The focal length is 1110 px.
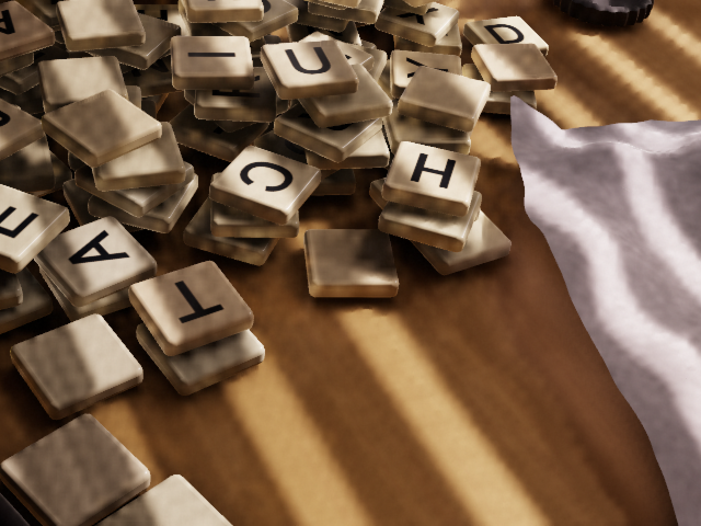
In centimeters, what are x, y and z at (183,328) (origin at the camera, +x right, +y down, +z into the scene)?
(-3.1, 1.2, 20.8)

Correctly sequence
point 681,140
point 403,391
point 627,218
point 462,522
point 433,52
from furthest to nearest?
point 433,52 → point 681,140 → point 627,218 → point 403,391 → point 462,522

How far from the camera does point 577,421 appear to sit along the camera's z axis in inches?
8.34

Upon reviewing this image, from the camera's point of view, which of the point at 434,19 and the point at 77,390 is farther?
the point at 434,19

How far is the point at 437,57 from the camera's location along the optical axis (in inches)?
11.57

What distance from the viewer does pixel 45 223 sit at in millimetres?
214

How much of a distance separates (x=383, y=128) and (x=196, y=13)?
0.053 meters

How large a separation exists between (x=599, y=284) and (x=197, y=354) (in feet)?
0.269

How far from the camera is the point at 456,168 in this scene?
0.241 metres

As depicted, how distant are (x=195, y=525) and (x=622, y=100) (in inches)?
7.14

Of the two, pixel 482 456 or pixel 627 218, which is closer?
pixel 482 456

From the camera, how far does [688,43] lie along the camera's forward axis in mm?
332

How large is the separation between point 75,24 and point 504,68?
0.110 metres

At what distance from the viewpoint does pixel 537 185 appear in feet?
0.811

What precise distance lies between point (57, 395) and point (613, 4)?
0.215 metres

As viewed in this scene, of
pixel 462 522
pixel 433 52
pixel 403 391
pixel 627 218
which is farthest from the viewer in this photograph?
pixel 433 52

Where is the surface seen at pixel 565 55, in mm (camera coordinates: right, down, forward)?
(62, -60, 320)

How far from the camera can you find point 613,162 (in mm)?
256

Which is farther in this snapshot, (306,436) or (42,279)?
(42,279)

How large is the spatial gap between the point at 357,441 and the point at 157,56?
117 millimetres

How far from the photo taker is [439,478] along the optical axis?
0.650 feet

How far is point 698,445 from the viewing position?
0.198m

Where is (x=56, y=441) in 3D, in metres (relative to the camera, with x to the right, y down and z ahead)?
(-0.051, 0.031, 0.191)
